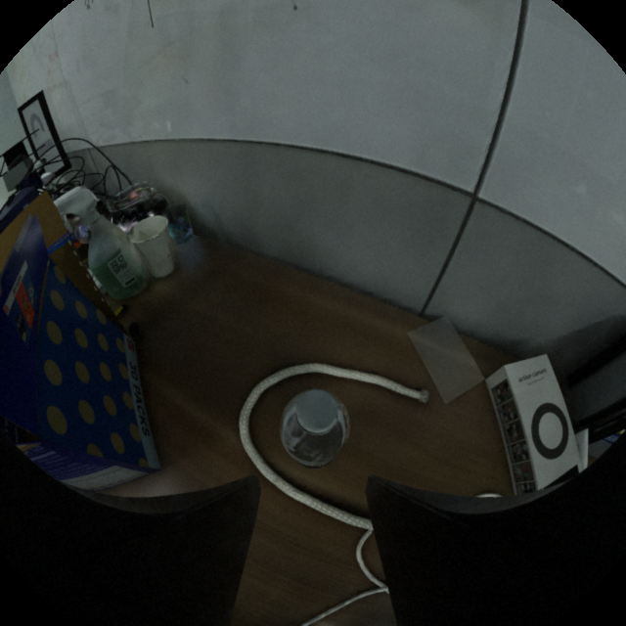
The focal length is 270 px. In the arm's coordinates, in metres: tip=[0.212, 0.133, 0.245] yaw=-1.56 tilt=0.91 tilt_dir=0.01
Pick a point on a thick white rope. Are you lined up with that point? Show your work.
Thick white rope: pixel (251, 451)
Going straight down, the gripper lands at: (314, 481)
Gap right in the image ≈ -0.082 m
Gap up in the image ≈ 0.038 m
Image right, in the arm's axes = (cos(yaw), sin(yaw)) = (cos(-1.56), sin(-1.56)) = (0.011, -1.000)
Image up, in the arm's axes = (-sin(yaw), cos(yaw)) = (1.000, 0.011)
Move = gap right × image right + gap up × image up = -0.082 × (0.011, -1.000) + 0.038 × (1.000, 0.011) = (0.037, 0.082) m
Target = tip + move = (0.212, 0.133) + (0.037, 0.082) = (0.249, 0.215) m
Distance to move = √(0.037² + 0.082²) = 0.090 m
Lined up (within 0.02 m)? 0.090 ≥ 0.02, so no
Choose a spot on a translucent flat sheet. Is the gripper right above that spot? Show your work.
Translucent flat sheet: pixel (446, 375)
Going straight down, the gripper lands at: (314, 481)
Gap right in the image ≈ 0.210 m
Gap up in the image ≈ 0.144 m
Image right, in the arm's axes = (cos(yaw), sin(yaw)) = (cos(-1.56), sin(-1.56)) = (0.011, -1.000)
Image up, in the arm's axes = (-sin(yaw), cos(yaw)) = (1.000, 0.011)
Move = gap right × image right + gap up × image up = 0.210 × (0.011, -1.000) + 0.144 × (1.000, 0.011) = (0.146, -0.208) m
Target = tip + move = (0.212, 0.133) + (0.146, -0.208) = (0.358, -0.075) m
Distance to move = √(0.146² + (-0.208)²) = 0.254 m
Lined up (within 0.02 m)? 0.254 ≥ 0.02, so no
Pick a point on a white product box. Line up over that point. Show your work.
White product box: pixel (519, 407)
Going straight down, the gripper lands at: (314, 481)
Gap right in the image ≈ 0.293 m
Gap up in the image ≈ 0.060 m
Image right, in the arm's axes = (cos(yaw), sin(yaw)) = (cos(-1.56), sin(-1.56)) = (0.011, -1.000)
Image up, in the arm's axes = (-sin(yaw), cos(yaw)) = (1.000, 0.011)
Move = gap right × image right + gap up × image up = 0.293 × (0.011, -1.000) + 0.060 × (1.000, 0.011) = (0.063, -0.292) m
Target = tip + move = (0.212, 0.133) + (0.063, -0.292) = (0.275, -0.159) m
Distance to move = √(0.063² + (-0.292)²) = 0.299 m
Already lined up (within 0.02 m)? 0.299 ≥ 0.02, so no
